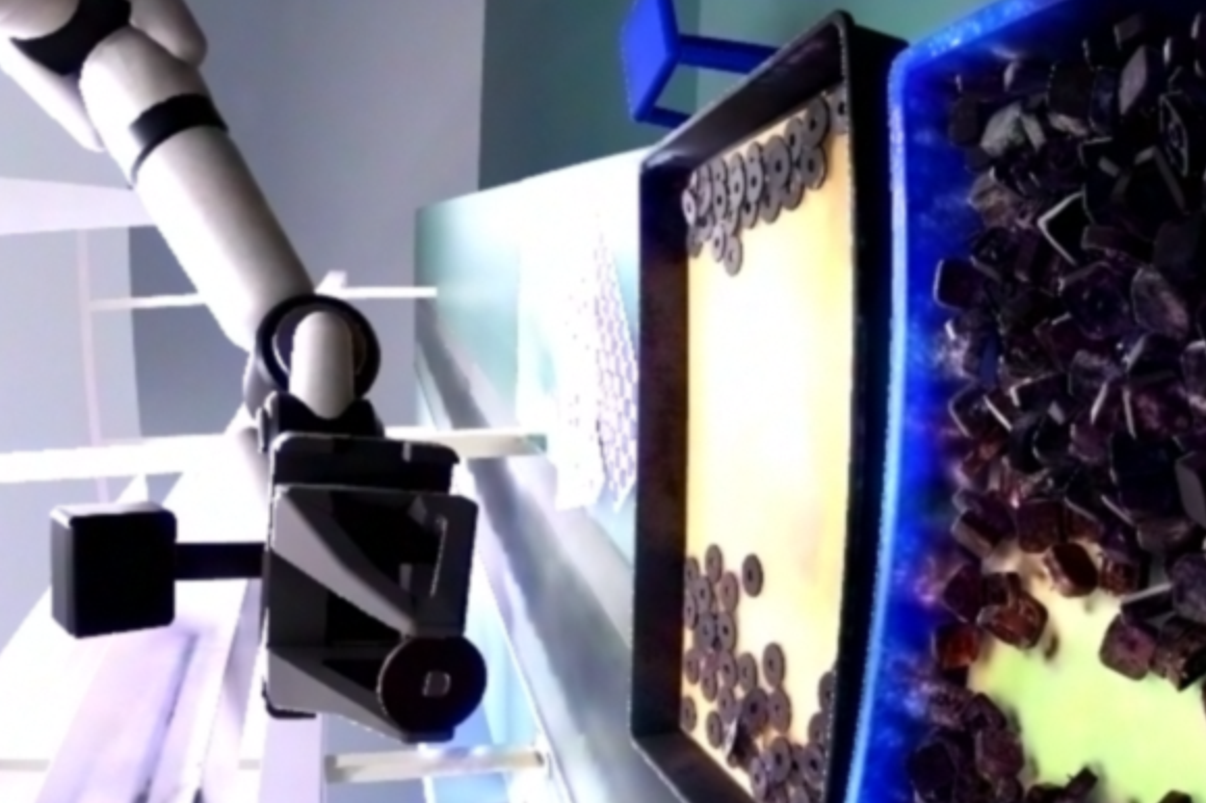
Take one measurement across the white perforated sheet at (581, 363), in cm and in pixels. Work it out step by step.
Real span ≈ 31.8 cm
Edge pixels: (581, 237), (581, 505)
Span in pixels = 505 - 237 = 268 px
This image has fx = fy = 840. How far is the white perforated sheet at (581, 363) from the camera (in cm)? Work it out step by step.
Depth = focal length * real span / span in pixels = 840 * 31.8 / 268 = 99.7 cm
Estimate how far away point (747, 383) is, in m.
0.56
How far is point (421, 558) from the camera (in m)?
0.27
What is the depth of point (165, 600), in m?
0.27
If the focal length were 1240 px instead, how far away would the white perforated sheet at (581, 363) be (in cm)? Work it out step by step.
Depth = focal length * real span / span in pixels = 1240 * 31.8 / 268 = 147.1 cm
